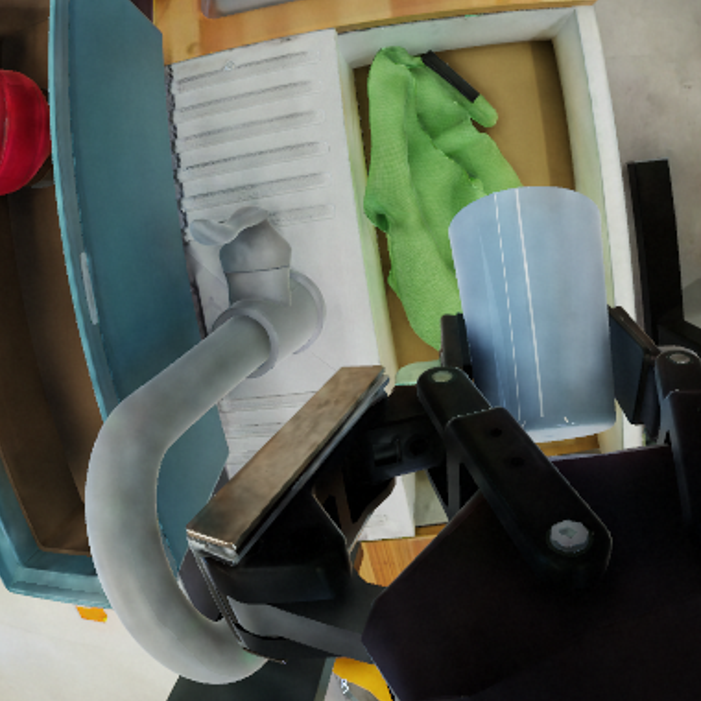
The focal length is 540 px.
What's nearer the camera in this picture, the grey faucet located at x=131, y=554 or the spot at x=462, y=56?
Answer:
Pretty sure it's the grey faucet located at x=131, y=554.
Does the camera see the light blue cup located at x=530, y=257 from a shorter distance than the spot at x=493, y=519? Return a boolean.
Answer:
false
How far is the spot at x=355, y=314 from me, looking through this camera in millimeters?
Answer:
316 mm, roughly.
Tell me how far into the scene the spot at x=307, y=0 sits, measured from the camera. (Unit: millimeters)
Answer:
Looks like 270 mm.
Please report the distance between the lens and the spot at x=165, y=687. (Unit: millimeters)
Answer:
It's about 1299 mm away.
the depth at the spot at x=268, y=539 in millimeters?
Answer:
81 mm.
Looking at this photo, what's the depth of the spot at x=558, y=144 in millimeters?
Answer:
Its depth is about 339 mm.
